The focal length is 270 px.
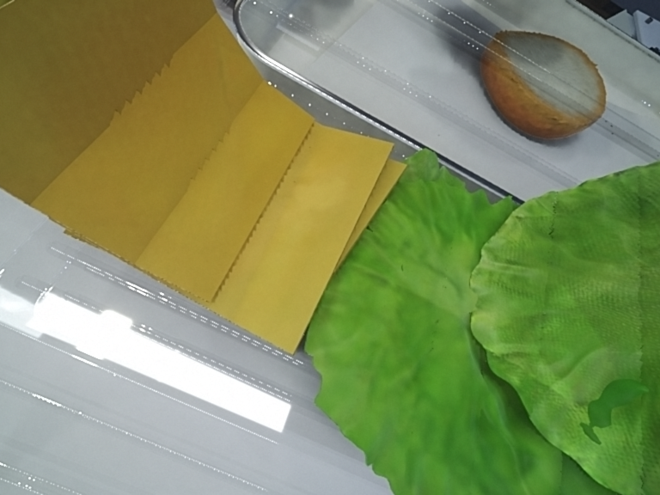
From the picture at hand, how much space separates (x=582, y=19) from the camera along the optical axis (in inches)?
10.76

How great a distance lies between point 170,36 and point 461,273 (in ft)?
0.393

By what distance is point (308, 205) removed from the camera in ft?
0.299

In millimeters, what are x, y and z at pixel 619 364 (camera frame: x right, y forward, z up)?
(79, 87, -33)

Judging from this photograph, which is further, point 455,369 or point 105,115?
point 455,369

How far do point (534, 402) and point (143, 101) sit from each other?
0.450 ft

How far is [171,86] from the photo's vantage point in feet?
0.235

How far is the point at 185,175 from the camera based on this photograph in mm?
75

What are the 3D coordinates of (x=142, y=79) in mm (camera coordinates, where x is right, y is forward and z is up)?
(-49, 65, 43)

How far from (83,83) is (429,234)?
11.0 cm

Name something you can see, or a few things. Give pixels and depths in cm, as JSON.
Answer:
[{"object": "yellow cheese slice", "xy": [316, 204], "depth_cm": 9.1}]

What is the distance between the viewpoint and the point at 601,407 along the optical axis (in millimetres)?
84

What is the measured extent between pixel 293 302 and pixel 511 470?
7.7cm

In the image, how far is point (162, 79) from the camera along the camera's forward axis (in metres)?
0.070

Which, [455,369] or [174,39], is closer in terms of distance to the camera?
[174,39]

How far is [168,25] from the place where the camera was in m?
0.069

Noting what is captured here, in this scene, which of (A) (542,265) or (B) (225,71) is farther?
(A) (542,265)

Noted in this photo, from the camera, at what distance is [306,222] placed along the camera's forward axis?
0.088 meters
